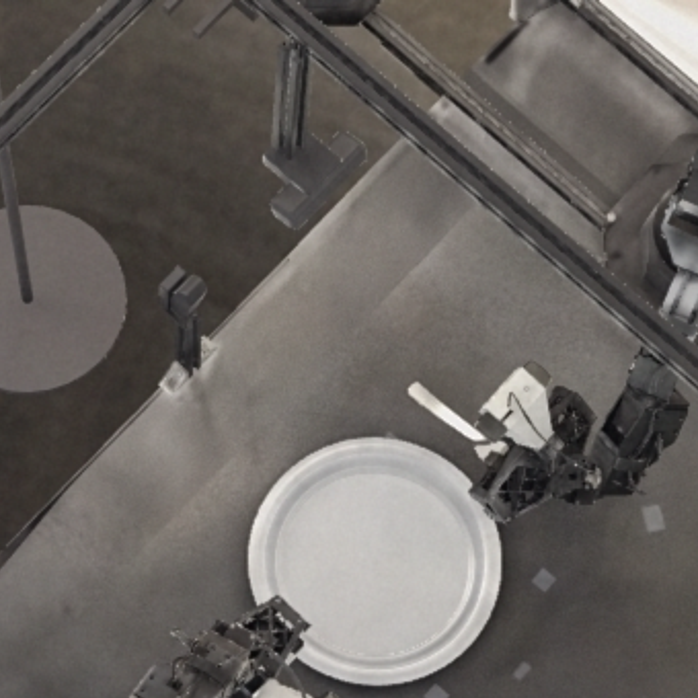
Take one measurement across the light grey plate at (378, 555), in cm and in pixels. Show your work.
Real span ≈ 26.1 cm
Edges: (301, 462), (453, 659)
Apparent span = √((453 − 301)² + (659 − 462)²) = 249 px
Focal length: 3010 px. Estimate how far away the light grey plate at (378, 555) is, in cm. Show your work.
Distance from the camera = focal length × real span / apparent span = 3010 × 26.1 / 249 = 315.5 cm
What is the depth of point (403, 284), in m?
3.23
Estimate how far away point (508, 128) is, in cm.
325.9
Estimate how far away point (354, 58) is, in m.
2.17
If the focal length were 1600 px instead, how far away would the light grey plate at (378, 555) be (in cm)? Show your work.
Distance from the camera = focal length × real span / apparent span = 1600 × 26.1 / 249 = 167.7 cm
